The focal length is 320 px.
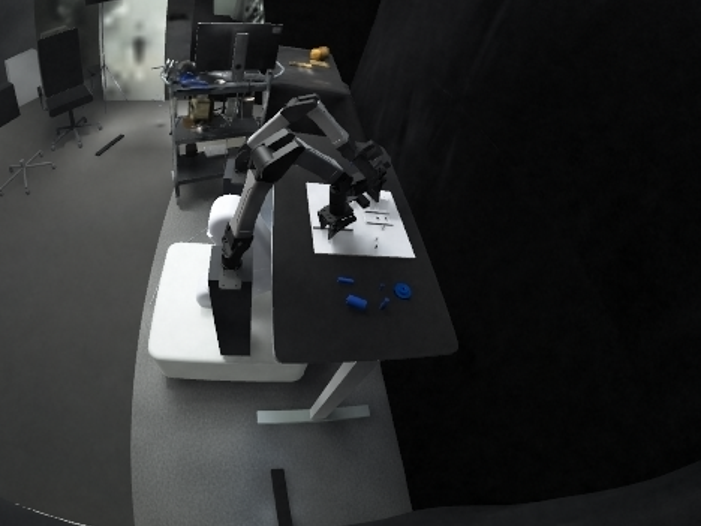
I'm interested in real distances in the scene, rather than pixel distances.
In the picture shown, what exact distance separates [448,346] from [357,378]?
32.9 centimetres

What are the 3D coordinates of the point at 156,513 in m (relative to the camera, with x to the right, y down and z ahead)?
(-0.940, 1.202, 1.030)

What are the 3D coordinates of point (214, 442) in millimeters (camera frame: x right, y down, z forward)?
(-689, 908, 1366)

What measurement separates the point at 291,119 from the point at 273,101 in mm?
1310

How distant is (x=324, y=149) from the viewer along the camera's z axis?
1531 mm

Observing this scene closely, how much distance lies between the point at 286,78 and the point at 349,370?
211.5 centimetres

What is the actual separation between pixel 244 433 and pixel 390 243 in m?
1.199

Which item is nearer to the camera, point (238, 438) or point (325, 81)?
point (238, 438)

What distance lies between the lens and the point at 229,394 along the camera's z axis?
155.2cm

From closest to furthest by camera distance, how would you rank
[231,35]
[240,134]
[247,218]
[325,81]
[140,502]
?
1. [247,218]
2. [140,502]
3. [231,35]
4. [240,134]
5. [325,81]

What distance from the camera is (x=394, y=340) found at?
3.147ft

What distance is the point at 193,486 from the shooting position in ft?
3.900

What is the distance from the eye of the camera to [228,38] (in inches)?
59.99

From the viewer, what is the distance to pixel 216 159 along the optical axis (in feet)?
7.545

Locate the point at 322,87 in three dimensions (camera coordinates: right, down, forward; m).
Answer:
(-0.206, -1.289, 2.140)

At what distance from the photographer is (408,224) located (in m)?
1.332

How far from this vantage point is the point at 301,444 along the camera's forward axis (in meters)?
1.494

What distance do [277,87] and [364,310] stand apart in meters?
1.831

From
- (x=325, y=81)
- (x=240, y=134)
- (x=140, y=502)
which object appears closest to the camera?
(x=140, y=502)

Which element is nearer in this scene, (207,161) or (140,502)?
(140,502)

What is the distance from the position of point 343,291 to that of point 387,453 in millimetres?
1127

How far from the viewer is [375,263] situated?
44.87 inches

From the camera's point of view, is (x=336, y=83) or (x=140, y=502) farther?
(x=336, y=83)
